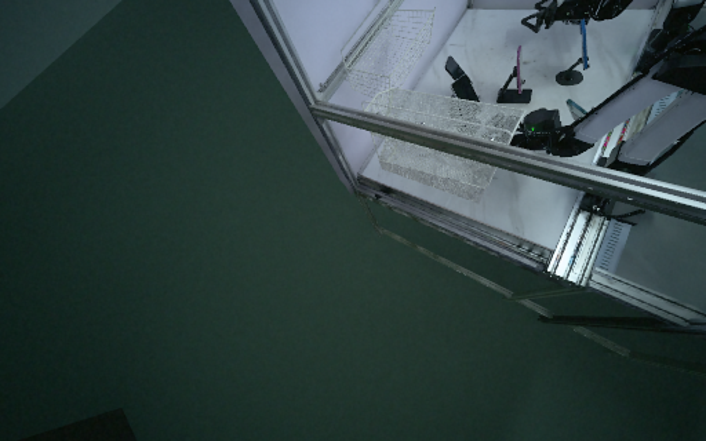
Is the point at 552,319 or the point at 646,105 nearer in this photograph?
the point at 646,105

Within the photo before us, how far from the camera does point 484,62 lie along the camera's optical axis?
989 mm

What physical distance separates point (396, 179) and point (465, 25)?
942 millimetres

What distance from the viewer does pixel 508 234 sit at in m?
0.728

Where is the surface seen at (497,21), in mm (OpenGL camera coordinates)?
(699, 966, -1063)

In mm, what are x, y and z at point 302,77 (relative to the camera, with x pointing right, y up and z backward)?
(-124, 351, -539)

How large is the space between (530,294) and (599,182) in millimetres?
812

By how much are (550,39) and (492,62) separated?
0.237 metres

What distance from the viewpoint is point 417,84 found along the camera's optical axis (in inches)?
42.11

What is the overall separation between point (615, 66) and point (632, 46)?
0.116 meters

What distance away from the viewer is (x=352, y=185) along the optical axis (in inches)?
37.59

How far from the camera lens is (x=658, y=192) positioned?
1.004 feet

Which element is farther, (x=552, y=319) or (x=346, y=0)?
(x=552, y=319)

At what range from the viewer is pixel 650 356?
0.865 meters

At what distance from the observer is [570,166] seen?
14.06 inches

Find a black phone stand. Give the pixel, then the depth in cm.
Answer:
(506,97), 88.0 cm

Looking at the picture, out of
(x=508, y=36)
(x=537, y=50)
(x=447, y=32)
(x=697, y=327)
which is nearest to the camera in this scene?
(x=697, y=327)

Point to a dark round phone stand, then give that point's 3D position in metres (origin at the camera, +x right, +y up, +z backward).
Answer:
[570, 75], at (0.832, 0.558, -0.840)

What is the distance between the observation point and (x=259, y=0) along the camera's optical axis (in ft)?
1.296
